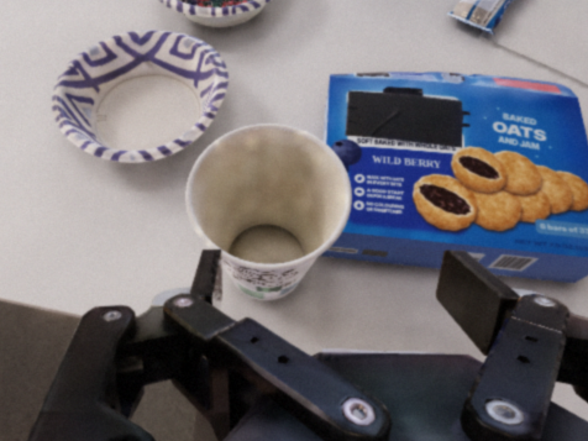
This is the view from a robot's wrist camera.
Q: How much distance separates the camera from the paper cup at pixel [293, 192]?
A: 28.0 cm
Q: Say how far the snack bar wrapper at pixel [474, 9] is from the paper cup at pixel [293, 192].
A: 30.6 cm
Q: hey which is further back, point [578, 116] or the snack bar wrapper at pixel [474, 9]
A: The snack bar wrapper at pixel [474, 9]
Q: Tell me the distance from the viewpoint to the empty patterned bowl at pixel [167, 88].
A: 39.0 cm
Q: Compute the depth of point [471, 64] in camera coordinates.
A: 42.9 cm
Q: Work out how far point [520, 215] is from the camera's viewpoint.
A: 30.5 cm
Q: Would you say point [10, 325] or point [167, 264] is farther from the camera?
A: Point [10, 325]
Q: What is the Euclidean distance between point [190, 164] and point [130, 66]?
A: 12.4 cm
